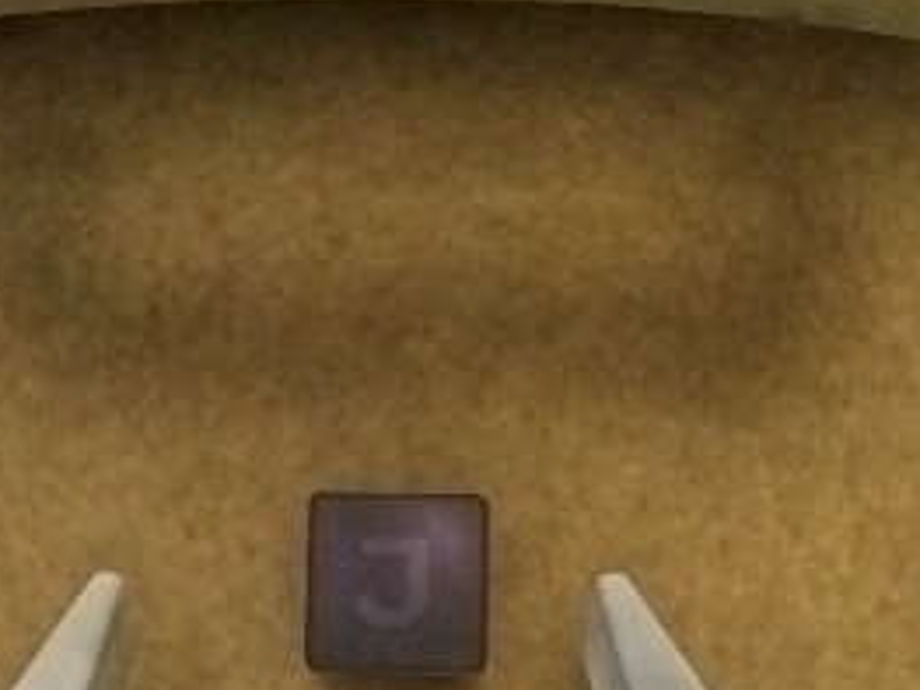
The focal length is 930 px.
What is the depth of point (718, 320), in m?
0.202
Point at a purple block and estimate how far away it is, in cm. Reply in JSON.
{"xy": [428, 548], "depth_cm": 15.8}
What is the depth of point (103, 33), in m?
0.224
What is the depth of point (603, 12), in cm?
22.4
